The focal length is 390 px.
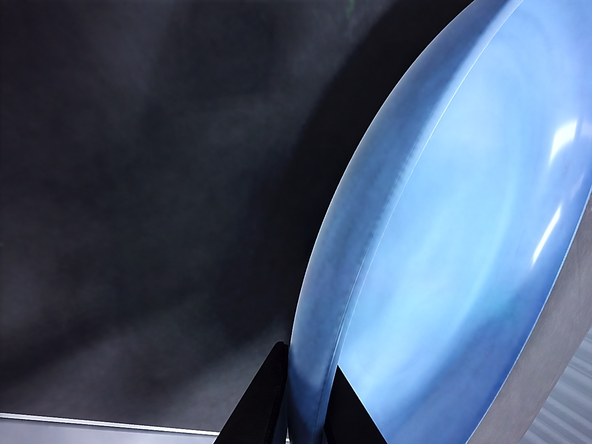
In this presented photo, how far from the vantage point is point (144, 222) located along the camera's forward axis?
3.56 inches

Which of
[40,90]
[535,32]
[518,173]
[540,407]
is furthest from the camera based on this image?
[540,407]

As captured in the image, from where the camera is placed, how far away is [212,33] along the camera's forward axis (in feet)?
0.28

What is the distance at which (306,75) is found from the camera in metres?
0.10

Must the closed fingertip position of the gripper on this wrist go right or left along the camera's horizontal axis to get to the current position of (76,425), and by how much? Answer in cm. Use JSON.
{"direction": "left", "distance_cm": 5.7}

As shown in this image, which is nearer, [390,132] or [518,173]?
[390,132]

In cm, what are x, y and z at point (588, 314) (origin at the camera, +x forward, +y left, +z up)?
(43.1, -31.9, -10.1)

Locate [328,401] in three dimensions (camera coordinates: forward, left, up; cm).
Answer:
(7.3, -0.6, -3.3)

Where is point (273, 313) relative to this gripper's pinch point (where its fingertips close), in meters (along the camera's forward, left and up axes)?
(0.021, 0.008, 0.007)

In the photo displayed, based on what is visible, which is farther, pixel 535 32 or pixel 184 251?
pixel 535 32

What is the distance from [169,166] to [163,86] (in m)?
0.02

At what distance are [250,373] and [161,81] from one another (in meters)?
0.10

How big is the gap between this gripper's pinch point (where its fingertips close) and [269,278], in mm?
26

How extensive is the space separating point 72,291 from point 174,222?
0.086ft

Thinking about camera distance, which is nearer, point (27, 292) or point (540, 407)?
point (27, 292)

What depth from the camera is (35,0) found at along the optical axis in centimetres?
6.5

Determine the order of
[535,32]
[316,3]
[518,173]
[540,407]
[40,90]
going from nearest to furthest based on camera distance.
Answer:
[40,90], [316,3], [535,32], [518,173], [540,407]

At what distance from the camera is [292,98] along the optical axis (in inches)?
4.04

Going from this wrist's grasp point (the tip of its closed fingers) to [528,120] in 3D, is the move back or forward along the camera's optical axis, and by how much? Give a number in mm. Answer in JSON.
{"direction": "forward", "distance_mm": 64}

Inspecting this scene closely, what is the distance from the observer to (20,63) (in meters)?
0.07

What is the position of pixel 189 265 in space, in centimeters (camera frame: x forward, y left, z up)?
(10.2, 2.8, -1.1)

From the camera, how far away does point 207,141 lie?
0.09m

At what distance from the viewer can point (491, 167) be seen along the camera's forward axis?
0.16 meters

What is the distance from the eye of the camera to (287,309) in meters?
0.13

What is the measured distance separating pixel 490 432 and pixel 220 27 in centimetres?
40.6

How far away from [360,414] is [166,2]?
0.09 m

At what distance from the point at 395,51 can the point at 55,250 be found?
0.10 meters
